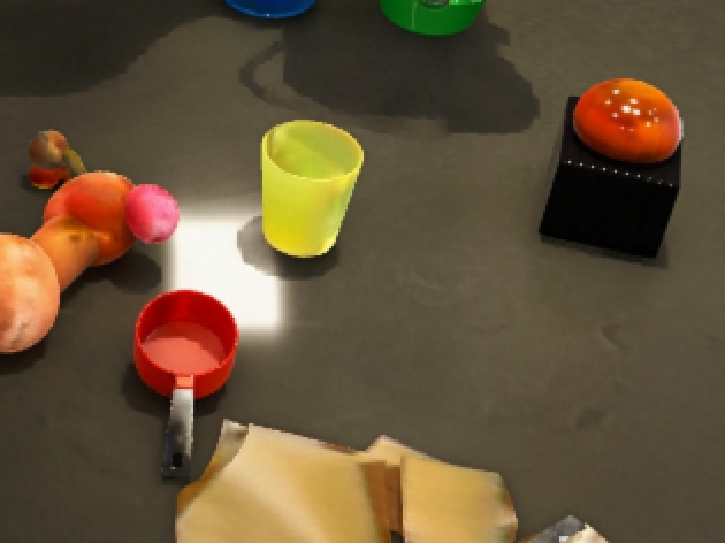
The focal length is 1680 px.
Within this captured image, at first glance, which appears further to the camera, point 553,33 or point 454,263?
point 553,33

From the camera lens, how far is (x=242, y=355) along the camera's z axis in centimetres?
120.8

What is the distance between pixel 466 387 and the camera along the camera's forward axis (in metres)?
1.22

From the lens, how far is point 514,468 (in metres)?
1.16

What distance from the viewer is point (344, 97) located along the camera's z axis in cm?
148.5

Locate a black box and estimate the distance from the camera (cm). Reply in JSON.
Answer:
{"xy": [601, 143], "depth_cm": 132.7}

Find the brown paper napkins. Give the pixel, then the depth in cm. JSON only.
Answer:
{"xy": [293, 541], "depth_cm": 107.5}

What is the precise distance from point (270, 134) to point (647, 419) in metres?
0.35

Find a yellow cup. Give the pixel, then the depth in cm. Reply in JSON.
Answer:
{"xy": [314, 150], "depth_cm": 131.3}

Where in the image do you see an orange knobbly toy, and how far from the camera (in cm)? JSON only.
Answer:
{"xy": [24, 270], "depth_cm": 114.7}

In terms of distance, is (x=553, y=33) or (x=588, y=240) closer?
(x=588, y=240)

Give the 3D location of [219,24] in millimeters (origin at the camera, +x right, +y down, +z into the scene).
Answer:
(-132, -229, 1550)

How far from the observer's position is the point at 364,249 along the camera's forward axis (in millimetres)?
1323

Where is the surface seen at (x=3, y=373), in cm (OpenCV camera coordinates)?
(-24.9, 7.1, 115.6)

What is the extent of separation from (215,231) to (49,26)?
319mm

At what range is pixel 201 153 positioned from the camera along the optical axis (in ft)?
4.56

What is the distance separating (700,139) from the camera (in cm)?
151.7

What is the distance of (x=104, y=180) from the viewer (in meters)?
1.23

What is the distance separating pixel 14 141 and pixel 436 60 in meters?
0.41

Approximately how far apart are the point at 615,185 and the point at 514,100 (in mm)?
220
